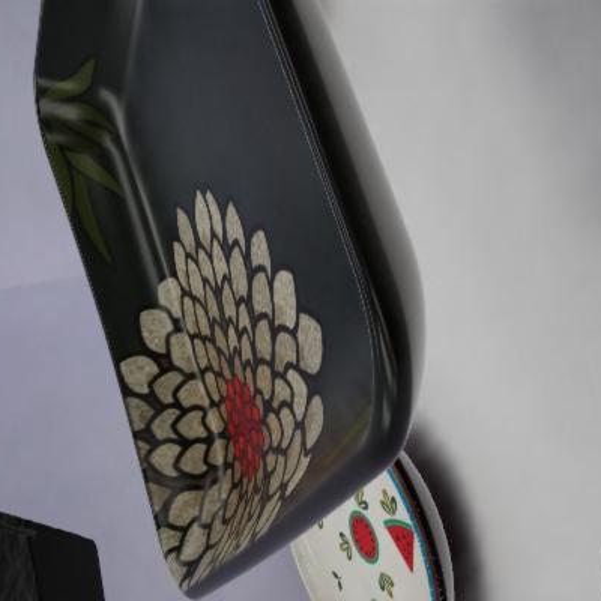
<question>Where's point column 293, row 511 relative to the claw, left or right?</question>
<answer>Left</answer>
<question>Side of the black square plate at column 151, row 104 with respect to the end effector: left or right?</question>
<answer>Left</answer>
<question>Is point column 332, row 110 left or right of the gripper, and by how much (millimetres)?</question>
<answer>Left: 4 mm</answer>
